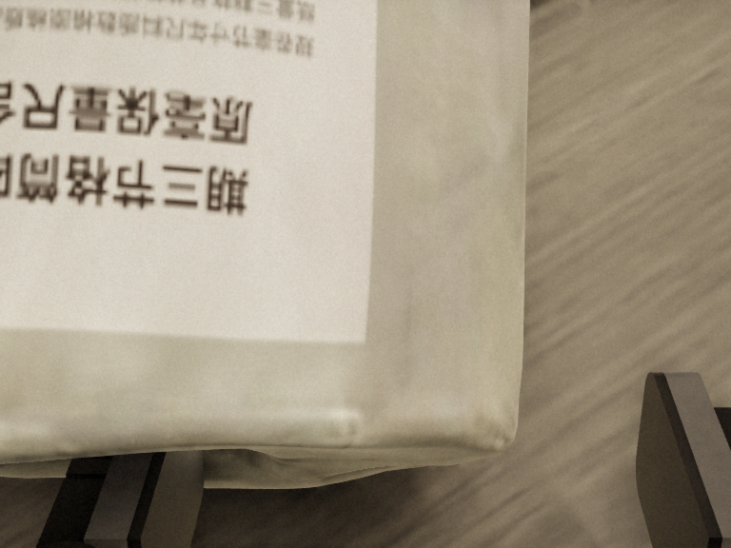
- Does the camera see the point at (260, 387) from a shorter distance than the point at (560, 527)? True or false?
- True
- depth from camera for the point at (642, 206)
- 0.232 m
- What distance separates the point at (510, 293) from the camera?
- 0.145 m
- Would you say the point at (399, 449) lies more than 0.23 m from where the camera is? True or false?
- False
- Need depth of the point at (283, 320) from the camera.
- 0.115 m
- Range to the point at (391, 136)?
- 0.123 m
